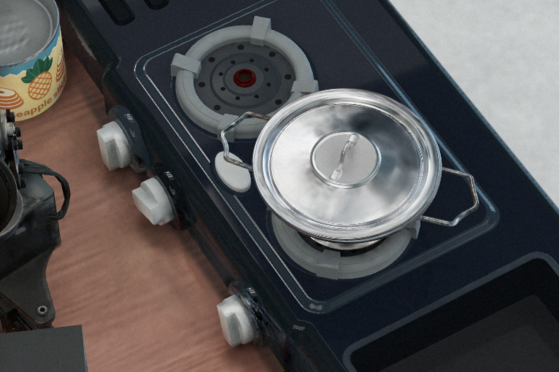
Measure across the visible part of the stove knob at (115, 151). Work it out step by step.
True size ≈ 2.7 cm
Opposite edges: (106, 124), (121, 167)
Size in the image = sqrt((121 - 106)^2 + (167 - 124)^2) = 46 px
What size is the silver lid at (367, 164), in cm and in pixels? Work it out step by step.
True size ≈ 10.0 cm
Opposite edges: (251, 164), (439, 164)
Size in the image = 439 - 251 = 188 px
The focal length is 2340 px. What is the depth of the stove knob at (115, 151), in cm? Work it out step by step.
Depth = focal length * true size / size in the image = 2340 * 2.7 / 46 = 137.3 cm
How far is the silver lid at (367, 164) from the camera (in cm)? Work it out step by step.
Depth = focal length * true size / size in the image = 2340 * 10.0 / 188 = 124.5 cm
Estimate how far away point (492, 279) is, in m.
1.274
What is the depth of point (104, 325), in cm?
131.6
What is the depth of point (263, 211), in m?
1.303
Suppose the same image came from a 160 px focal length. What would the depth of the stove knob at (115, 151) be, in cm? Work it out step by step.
Depth = focal length * true size / size in the image = 160 * 2.7 / 46 = 9.4 cm
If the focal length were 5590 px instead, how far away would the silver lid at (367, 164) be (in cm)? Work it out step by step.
Depth = focal length * true size / size in the image = 5590 * 10.0 / 188 = 297.3 cm
